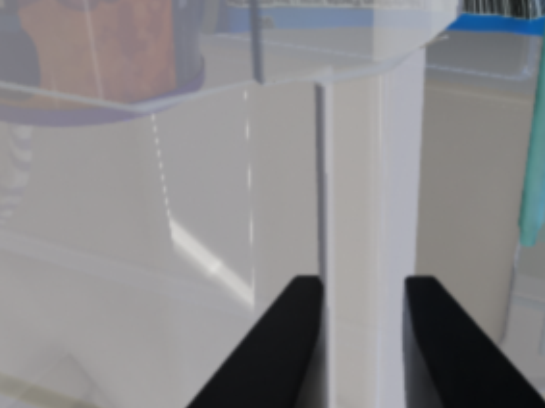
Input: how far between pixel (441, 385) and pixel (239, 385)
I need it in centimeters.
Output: 2.0 centimeters.
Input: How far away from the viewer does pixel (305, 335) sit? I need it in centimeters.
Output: 8.8 centimeters.
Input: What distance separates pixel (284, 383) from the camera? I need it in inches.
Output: 3.1 inches.
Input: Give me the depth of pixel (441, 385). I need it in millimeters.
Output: 77 millimeters.
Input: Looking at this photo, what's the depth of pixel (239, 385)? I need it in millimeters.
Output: 79 millimeters.
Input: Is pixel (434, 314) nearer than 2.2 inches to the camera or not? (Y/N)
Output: N.
